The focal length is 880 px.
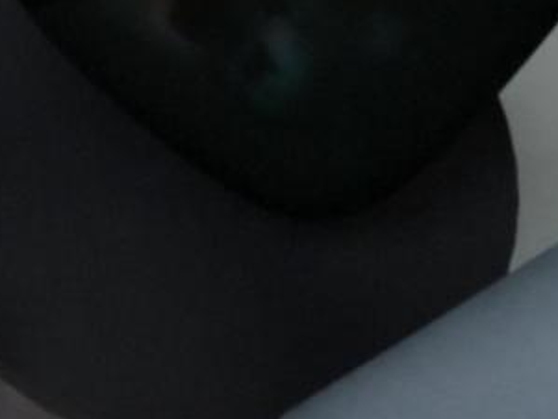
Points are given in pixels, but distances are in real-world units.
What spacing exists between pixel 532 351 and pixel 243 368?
8.12 inches

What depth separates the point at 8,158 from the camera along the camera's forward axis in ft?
1.321

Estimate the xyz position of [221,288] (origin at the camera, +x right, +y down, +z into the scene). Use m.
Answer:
(-0.027, 0.037, 0.412)

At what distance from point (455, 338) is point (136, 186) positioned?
0.698 feet

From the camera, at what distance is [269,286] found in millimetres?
420

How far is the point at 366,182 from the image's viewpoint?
325 millimetres

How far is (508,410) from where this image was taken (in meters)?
0.228

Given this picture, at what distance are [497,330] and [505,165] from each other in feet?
0.948

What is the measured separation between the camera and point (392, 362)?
0.940 ft

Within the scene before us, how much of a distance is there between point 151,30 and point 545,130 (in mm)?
674

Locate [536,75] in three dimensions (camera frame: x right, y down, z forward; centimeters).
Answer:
(27.6, -14.4, 93.5)

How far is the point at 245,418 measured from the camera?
390 mm

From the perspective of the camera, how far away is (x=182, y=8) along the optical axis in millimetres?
283

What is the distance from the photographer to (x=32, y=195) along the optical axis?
39.9 centimetres

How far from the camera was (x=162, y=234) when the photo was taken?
1.354 ft

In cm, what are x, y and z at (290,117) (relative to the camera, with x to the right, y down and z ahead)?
(0.4, -3.1, 29.3)
